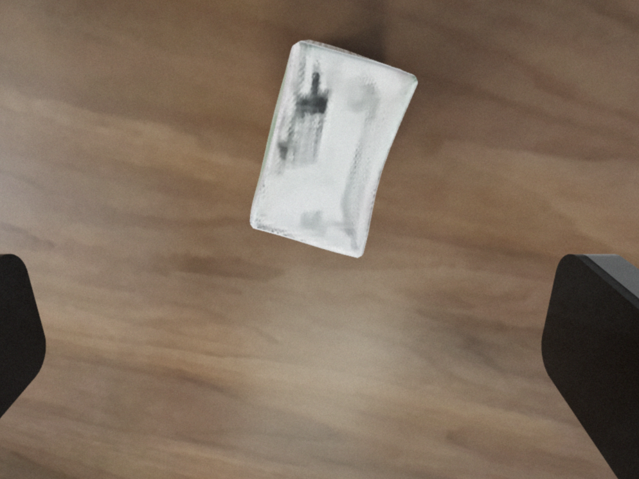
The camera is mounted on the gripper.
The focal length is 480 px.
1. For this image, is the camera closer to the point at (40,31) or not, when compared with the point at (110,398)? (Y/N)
Y
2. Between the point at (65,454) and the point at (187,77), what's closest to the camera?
The point at (187,77)
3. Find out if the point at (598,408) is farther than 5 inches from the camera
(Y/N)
N
